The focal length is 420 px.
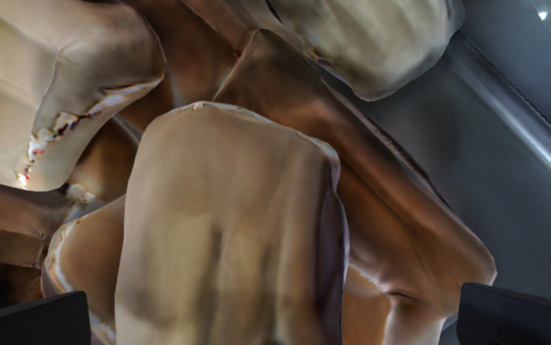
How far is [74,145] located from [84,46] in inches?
1.29

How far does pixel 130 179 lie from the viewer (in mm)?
122

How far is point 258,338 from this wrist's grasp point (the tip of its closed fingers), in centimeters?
0.7

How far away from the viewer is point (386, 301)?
127 mm

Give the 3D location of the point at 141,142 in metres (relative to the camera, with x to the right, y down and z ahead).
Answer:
(-0.040, -0.009, 0.125)

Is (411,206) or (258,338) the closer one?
(258,338)

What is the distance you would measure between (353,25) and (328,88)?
0.046 meters

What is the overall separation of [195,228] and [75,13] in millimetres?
65

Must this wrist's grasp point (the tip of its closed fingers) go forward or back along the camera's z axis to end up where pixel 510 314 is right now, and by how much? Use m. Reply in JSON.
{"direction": "back", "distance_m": 0.023}

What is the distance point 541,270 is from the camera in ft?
0.681

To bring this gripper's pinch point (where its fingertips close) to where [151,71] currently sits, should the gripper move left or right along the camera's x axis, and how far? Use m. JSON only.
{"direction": "left", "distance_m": 0.036}

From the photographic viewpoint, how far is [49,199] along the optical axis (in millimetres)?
148

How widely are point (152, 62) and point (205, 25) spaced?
1.09 inches

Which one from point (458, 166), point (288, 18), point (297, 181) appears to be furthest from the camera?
point (458, 166)

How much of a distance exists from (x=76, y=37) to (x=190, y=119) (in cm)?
3.5

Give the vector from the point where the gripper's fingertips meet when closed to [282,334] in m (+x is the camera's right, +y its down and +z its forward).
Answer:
(0.003, 0.006, 0.002)

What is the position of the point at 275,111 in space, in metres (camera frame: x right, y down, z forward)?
(0.000, -0.020, 0.139)

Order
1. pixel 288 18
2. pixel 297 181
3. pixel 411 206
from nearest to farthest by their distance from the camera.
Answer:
pixel 297 181 → pixel 411 206 → pixel 288 18

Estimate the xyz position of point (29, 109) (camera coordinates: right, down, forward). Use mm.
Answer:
(-68, -17, 116)

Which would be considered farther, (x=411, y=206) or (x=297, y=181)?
(x=411, y=206)

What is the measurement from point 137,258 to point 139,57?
5.8 centimetres

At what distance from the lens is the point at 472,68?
225mm

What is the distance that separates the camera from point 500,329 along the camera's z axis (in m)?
0.082

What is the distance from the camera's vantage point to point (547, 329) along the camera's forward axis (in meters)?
0.069

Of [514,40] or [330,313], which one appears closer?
[330,313]

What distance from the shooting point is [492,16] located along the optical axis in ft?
0.774

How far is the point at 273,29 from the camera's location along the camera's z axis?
160 mm
